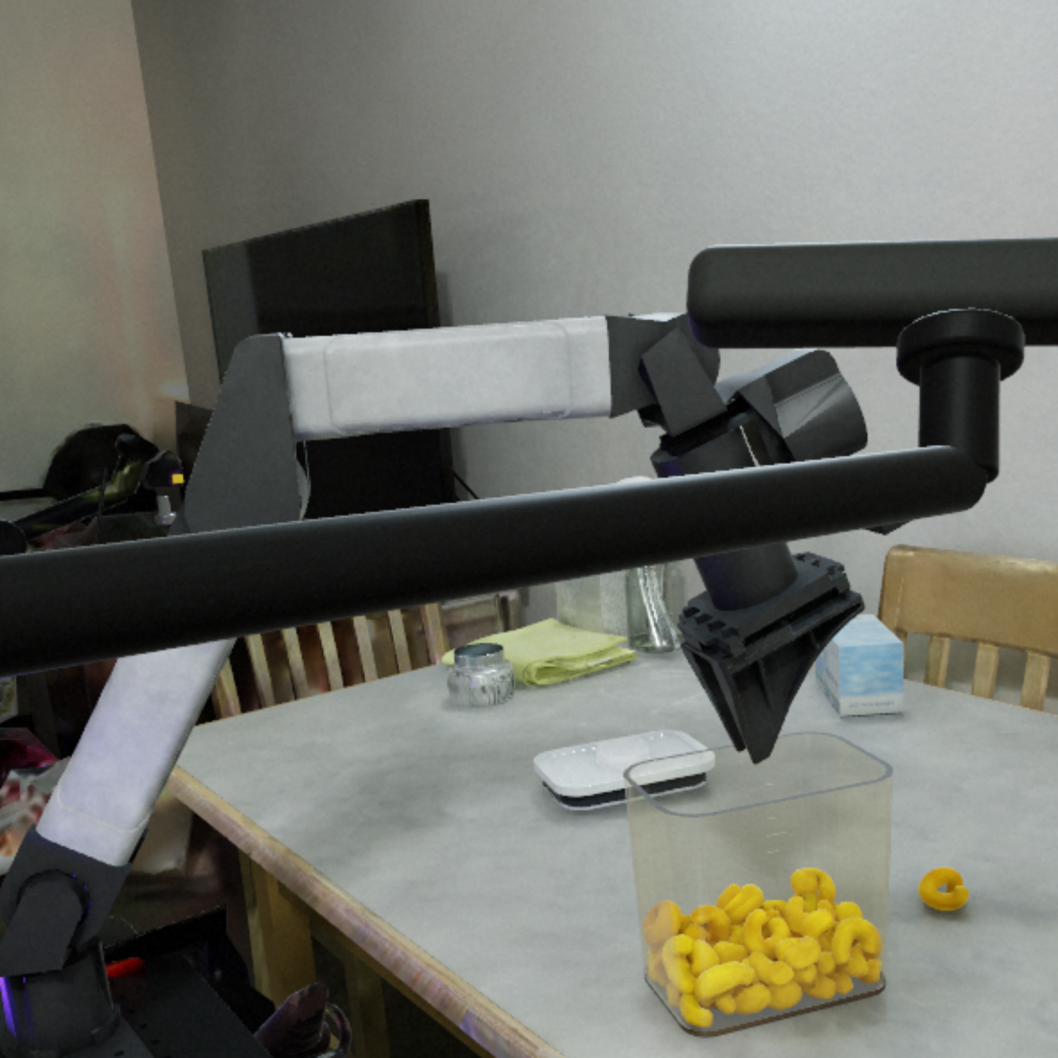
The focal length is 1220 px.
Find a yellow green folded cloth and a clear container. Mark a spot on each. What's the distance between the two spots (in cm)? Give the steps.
Yellow green folded cloth: pixel (546, 661), depth ≈ 151.7 cm
Clear container: pixel (726, 943), depth ≈ 74.1 cm
Offset across the image ≈ 18.7 cm
Depth offset = 151.7 − 74.1 = 77.6 cm
Total distance = √(offset across the image² + depth offset²) = √(18.7² + 77.6²) = 79.8 cm
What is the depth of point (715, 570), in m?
0.739
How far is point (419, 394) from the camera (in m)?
0.684
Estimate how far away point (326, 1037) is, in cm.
81.2
